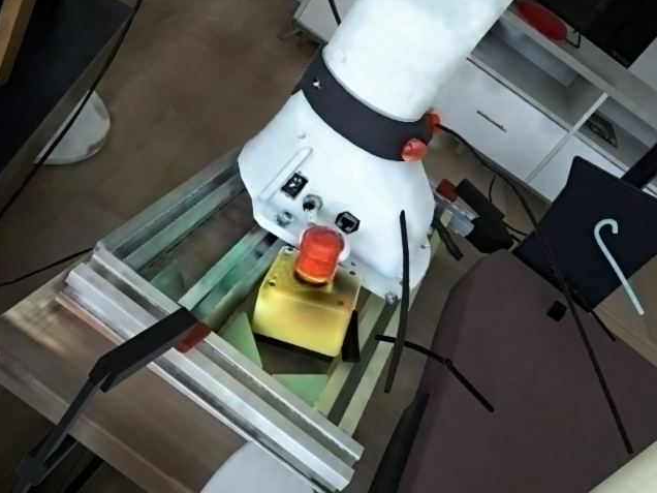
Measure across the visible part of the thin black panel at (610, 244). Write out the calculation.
Real size ≈ 13.4 cm
Endpoints: (546, 210), (645, 263)
Size in pixels = sqrt((645 - 546)^2 + (263 - 210)^2) = 112 px
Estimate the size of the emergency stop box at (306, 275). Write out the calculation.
Real size ≈ 10.8 cm
Endpoints: (306, 228), (306, 356)
Size in pixels = 356 - 228 = 128 px
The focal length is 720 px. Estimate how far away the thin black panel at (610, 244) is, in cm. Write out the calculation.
Depth = focal length * real size / size in pixels = 720 * 13.4 / 112 = 86.1 cm
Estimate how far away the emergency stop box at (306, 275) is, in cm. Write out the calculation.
Depth = focal length * real size / size in pixels = 720 * 10.8 / 128 = 60.8 cm
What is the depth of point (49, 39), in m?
1.228
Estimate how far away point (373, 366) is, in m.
0.628
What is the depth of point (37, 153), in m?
1.205
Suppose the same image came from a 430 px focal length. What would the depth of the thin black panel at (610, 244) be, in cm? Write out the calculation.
Depth = focal length * real size / size in pixels = 430 * 13.4 / 112 = 51.4 cm
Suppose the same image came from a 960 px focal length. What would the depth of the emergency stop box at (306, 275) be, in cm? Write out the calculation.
Depth = focal length * real size / size in pixels = 960 * 10.8 / 128 = 81.0 cm
